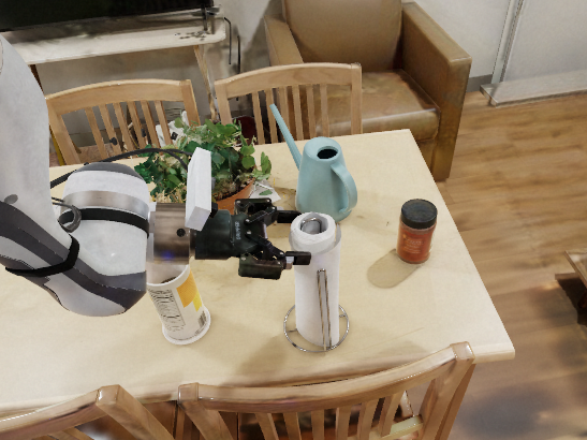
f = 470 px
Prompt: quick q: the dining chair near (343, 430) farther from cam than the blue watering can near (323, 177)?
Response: No.

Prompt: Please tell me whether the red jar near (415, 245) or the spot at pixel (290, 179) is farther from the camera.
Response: The spot at pixel (290, 179).

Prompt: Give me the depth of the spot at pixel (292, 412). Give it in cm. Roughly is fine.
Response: 74 cm.

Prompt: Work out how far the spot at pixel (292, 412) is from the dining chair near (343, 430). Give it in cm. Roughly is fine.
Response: 18 cm.

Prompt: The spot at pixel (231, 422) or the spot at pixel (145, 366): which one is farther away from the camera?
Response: The spot at pixel (231, 422).

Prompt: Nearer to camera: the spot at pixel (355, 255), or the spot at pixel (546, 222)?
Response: The spot at pixel (355, 255).

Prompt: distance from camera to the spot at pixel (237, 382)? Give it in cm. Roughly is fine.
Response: 83 cm.

